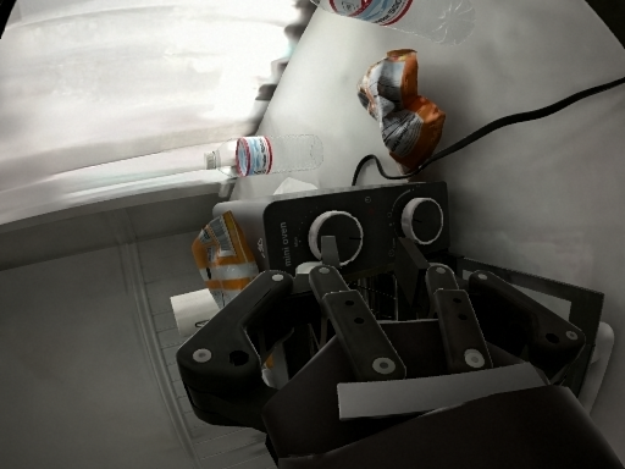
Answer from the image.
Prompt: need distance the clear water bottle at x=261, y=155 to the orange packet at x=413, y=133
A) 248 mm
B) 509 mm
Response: A

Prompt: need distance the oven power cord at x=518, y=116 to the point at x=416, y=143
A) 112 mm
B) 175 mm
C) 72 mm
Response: A

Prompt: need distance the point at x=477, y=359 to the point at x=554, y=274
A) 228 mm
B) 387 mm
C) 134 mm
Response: A

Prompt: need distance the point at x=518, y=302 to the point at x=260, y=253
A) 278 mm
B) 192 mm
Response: B

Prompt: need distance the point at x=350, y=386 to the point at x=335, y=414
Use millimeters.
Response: 8 mm.

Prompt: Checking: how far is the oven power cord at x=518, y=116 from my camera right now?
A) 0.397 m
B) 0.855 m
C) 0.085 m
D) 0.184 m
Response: D

